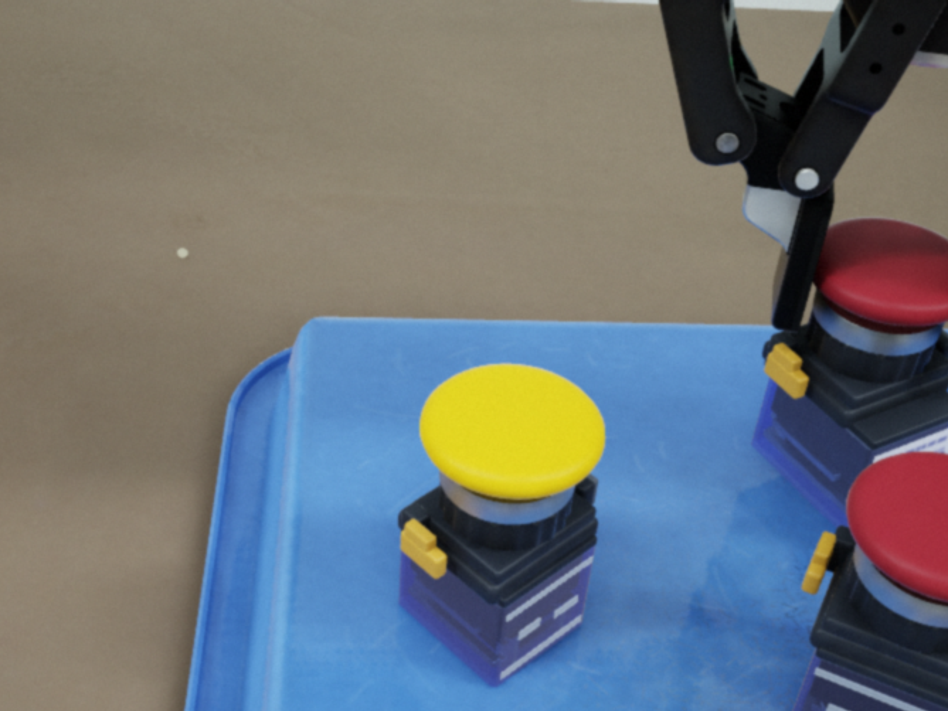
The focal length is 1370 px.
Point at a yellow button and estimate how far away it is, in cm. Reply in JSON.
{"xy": [537, 461], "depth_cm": 28.2}
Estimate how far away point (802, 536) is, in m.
0.358
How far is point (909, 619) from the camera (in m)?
0.276
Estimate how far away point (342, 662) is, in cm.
32.5
